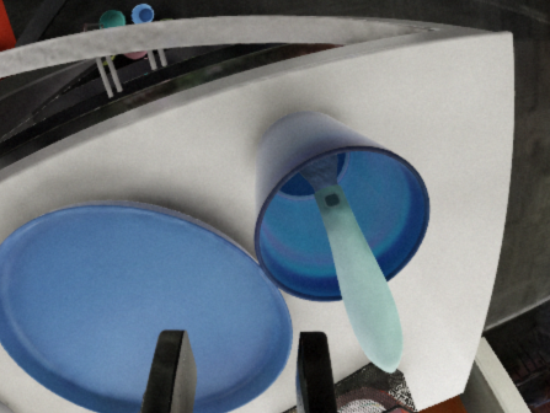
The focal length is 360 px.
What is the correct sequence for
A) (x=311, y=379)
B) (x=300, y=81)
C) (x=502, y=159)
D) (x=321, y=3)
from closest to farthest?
1. (x=311, y=379)
2. (x=300, y=81)
3. (x=502, y=159)
4. (x=321, y=3)

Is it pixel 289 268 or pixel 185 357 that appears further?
pixel 289 268

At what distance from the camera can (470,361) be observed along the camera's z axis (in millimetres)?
380

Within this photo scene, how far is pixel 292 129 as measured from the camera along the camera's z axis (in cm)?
16.7

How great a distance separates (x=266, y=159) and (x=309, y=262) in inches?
2.19

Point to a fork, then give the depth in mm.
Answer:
(352, 271), 158 mm

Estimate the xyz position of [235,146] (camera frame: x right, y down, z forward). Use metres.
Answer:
(-0.022, -0.034, 0.206)

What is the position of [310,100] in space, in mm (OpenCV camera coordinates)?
(20, -60, 199)

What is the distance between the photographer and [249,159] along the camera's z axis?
0.692ft

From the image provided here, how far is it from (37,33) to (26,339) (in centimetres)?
108.0

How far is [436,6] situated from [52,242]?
141.6 cm

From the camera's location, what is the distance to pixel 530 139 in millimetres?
1473

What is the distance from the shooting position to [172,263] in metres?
0.234

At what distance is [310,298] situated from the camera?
15.8 centimetres

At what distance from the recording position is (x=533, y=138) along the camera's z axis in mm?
1471

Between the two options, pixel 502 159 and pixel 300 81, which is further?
pixel 502 159

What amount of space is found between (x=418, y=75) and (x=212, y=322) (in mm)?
227

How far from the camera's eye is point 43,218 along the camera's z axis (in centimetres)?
18.2
